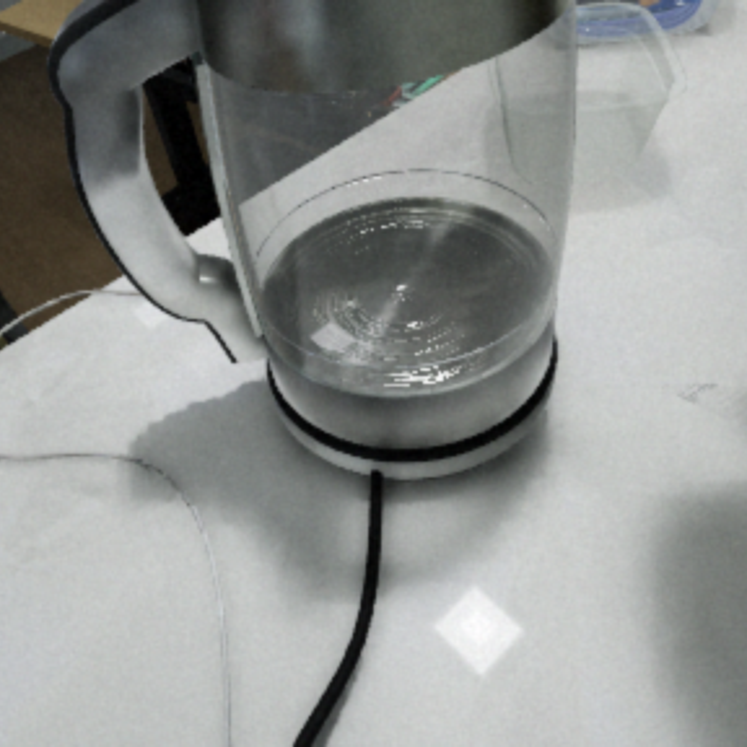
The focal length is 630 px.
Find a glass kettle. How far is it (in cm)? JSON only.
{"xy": [364, 317], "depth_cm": 24.2}
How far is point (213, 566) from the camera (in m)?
0.302
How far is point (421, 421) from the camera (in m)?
0.285
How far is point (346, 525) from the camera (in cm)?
30.7
